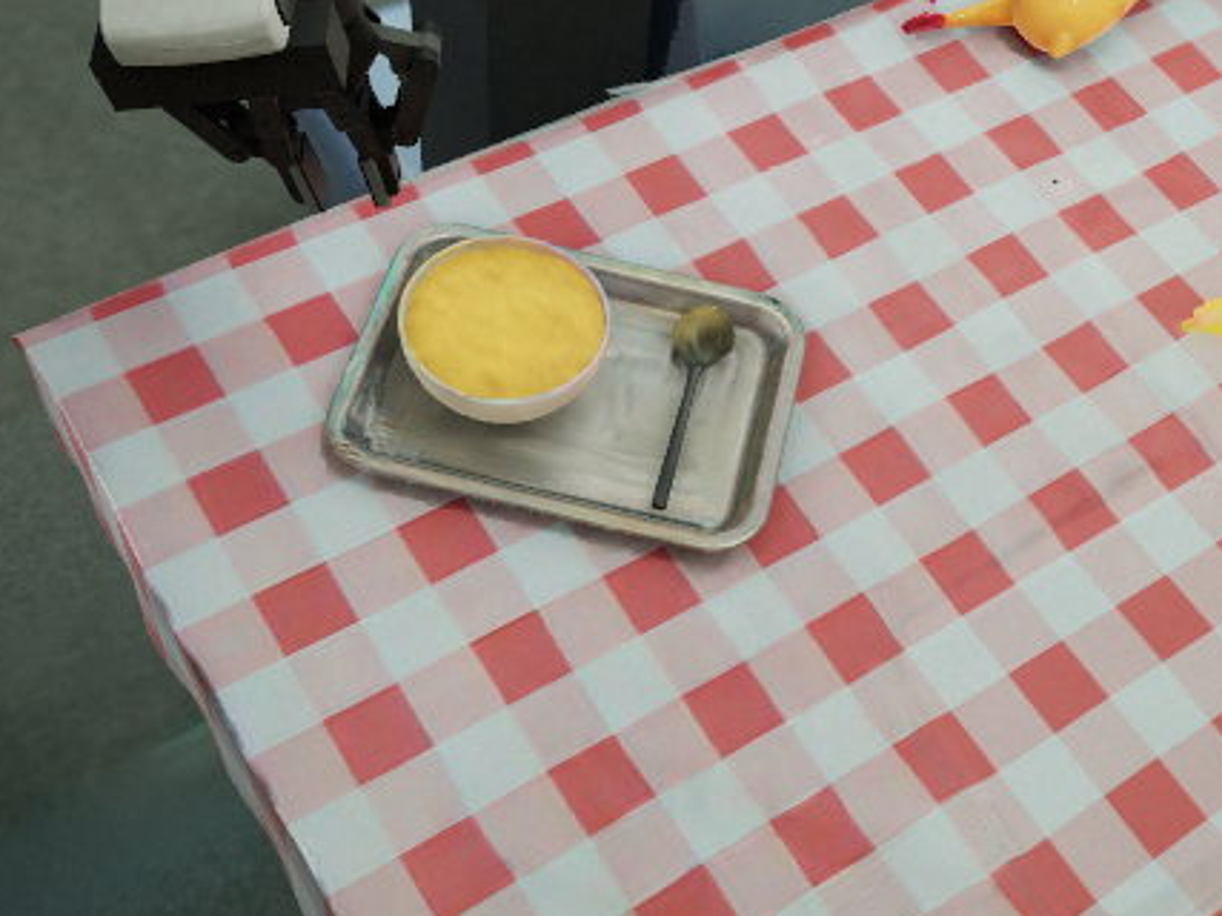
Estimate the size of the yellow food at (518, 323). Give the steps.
Physical span ≈ 10.8 cm
Endpoints: (407, 323), (603, 323)
Span in the image = 603 - 407 = 196 px
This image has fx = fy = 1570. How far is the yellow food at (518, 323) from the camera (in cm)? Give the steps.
Distance = focal length * physical span / span in the image = 1570 * 10.8 / 196 = 86.5 cm
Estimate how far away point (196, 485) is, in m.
0.848
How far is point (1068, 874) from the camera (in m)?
0.798
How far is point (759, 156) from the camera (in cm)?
103.9
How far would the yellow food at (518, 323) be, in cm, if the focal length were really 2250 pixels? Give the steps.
Distance = focal length * physical span / span in the image = 2250 * 10.8 / 196 = 124.0 cm
